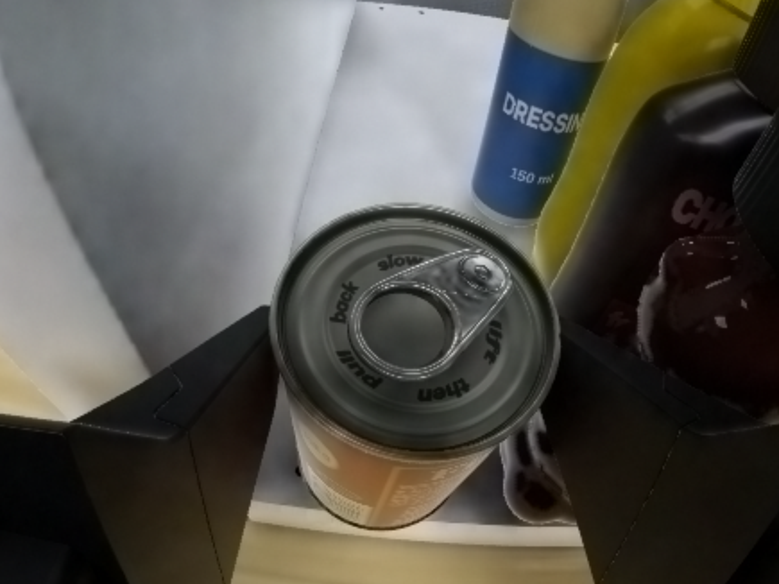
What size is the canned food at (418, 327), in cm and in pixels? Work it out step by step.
True size ≈ 6.5 cm
Edge pixels: (297, 449), (508, 238)
Size in pixels = √((508 − 297)² + (449 − 238)²) = 298 px
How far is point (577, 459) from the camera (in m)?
0.087
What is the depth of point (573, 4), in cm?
15.0
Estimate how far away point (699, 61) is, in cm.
11.3
